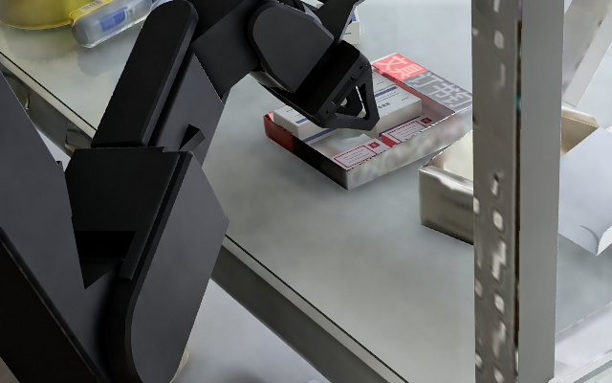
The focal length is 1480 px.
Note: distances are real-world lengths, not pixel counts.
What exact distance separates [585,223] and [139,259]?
1.215ft

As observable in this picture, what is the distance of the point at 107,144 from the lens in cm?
104.4

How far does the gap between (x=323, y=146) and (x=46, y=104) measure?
11.92 inches

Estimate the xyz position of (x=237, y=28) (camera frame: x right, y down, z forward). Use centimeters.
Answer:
(-5.2, -12.4, 112.4)

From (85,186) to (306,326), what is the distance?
8.93 inches

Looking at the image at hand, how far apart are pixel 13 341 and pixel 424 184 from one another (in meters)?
0.405

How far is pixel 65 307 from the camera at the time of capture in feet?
2.948

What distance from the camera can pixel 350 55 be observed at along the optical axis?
118.5 centimetres

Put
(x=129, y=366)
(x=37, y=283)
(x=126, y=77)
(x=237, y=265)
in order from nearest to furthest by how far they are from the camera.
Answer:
(x=37, y=283)
(x=129, y=366)
(x=126, y=77)
(x=237, y=265)

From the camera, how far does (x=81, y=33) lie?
1.534 m

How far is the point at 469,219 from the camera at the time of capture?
1.186 metres

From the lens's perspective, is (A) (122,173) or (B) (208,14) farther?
(B) (208,14)

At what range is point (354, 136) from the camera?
135.4 cm

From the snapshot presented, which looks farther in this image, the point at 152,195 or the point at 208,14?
the point at 208,14

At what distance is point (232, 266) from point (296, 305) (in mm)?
96

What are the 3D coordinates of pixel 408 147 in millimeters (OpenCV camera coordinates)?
(90, -38, 1301)

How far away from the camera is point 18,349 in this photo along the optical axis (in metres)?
0.932

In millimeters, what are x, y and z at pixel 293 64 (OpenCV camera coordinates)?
(-10, -99, 1160)

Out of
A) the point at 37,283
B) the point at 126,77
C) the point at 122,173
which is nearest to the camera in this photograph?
the point at 37,283

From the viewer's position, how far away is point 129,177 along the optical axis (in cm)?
100.7

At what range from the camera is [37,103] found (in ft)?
4.872

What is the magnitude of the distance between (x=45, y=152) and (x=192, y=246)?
164mm

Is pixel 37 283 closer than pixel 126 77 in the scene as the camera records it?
Yes
